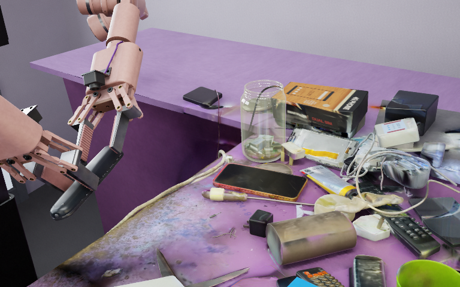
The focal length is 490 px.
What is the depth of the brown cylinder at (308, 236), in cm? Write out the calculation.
Physical span ≈ 12.9 cm
Opposite edges: (269, 245), (354, 226)
Span in the image = √((354 − 269)² + (245 − 226)²) = 87 px
Depth = focal length × physical span ÷ span in the image = 490 × 12.9 ÷ 87 = 72.7 cm
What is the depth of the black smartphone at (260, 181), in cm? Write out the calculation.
Physical span ≈ 16.7 cm
Opposite edges: (218, 173), (302, 190)
Span in the image = √((302 − 218)² + (190 − 173)²) = 86 px
Depth = focal length × physical span ÷ span in the image = 490 × 16.7 ÷ 86 = 95.2 cm
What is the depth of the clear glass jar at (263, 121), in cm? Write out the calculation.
Physical span ≈ 16.7 cm
Opposite edges: (263, 79), (263, 162)
Span in the image = 162 − 79 = 83 px
Depth = focal length × physical span ÷ span in the image = 490 × 16.7 ÷ 83 = 98.6 cm
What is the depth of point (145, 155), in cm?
157.9
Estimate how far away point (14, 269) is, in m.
1.29
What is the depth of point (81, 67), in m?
1.53
